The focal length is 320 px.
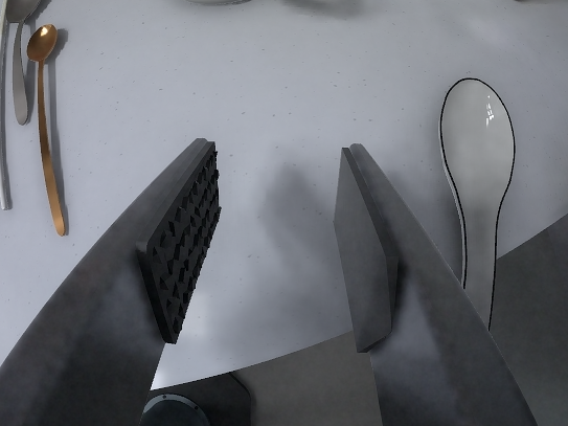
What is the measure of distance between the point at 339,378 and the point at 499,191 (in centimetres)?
89.6

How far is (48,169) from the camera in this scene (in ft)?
0.415

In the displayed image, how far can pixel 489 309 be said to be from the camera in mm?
109

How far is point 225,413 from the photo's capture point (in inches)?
31.45

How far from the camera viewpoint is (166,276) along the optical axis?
0.170 ft

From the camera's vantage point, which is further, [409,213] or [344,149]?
[344,149]

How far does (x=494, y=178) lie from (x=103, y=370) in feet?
0.525

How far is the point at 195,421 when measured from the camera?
73.6 cm

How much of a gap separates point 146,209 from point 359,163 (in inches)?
1.94

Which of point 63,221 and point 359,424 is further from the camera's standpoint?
point 359,424

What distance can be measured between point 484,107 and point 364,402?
0.964 metres

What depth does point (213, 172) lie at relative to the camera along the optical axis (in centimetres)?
8.9

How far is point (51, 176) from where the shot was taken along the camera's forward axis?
126 mm

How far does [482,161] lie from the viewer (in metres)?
0.135

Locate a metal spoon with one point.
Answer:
(19,9)

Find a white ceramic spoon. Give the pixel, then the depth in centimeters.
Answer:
[467,148], 13.7 centimeters

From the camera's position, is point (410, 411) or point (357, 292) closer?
point (410, 411)

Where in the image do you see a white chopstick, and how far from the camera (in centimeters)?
(1, 48), 14.7 centimeters

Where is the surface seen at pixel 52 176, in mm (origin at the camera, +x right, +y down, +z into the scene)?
(-111, -16, 126)

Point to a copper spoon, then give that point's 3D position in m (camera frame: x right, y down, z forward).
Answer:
[38, 45], at (-0.160, -0.107, 0.146)

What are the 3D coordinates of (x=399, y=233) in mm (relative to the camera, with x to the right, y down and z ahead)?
(18, 3, 49)
